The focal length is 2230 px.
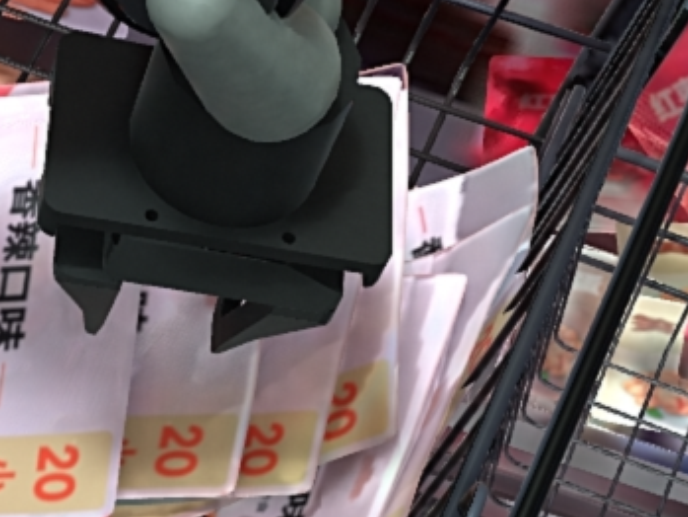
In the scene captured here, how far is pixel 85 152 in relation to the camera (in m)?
0.635

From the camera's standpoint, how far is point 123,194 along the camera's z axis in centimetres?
63.1

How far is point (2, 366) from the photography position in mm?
798

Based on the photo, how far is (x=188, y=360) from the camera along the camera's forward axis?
79.5 centimetres

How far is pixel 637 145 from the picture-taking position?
153.3 centimetres

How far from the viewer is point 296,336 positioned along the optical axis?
0.789 metres

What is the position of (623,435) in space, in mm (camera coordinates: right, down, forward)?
(183, 116, 1463)

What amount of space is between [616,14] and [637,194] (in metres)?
0.599

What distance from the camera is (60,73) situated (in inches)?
25.51

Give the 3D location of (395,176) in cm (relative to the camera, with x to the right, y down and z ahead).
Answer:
(1.9, -3.0, 82.4)

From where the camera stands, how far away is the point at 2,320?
0.807 meters

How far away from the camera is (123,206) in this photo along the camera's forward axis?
0.629m

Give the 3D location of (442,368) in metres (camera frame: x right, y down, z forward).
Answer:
(0.035, 0.039, 0.794)

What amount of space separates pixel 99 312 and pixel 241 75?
14.6 cm
